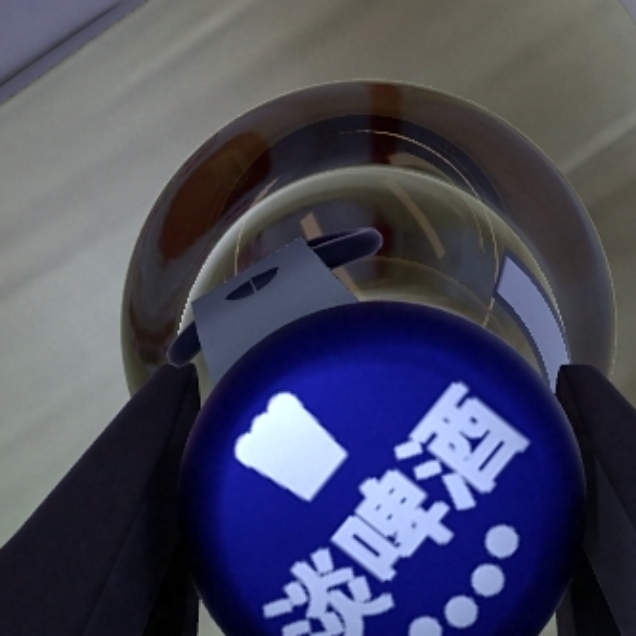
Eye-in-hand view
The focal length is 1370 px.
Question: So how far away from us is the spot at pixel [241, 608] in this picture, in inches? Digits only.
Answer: 3.6

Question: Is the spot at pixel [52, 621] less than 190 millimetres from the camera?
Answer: Yes

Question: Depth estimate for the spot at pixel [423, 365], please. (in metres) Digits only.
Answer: 0.090

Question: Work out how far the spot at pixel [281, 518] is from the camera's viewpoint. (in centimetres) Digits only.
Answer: 9.1

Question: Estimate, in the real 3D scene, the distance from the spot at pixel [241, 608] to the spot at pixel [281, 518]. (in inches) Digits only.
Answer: 0.3

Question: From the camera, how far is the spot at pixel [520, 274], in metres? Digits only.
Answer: 0.135

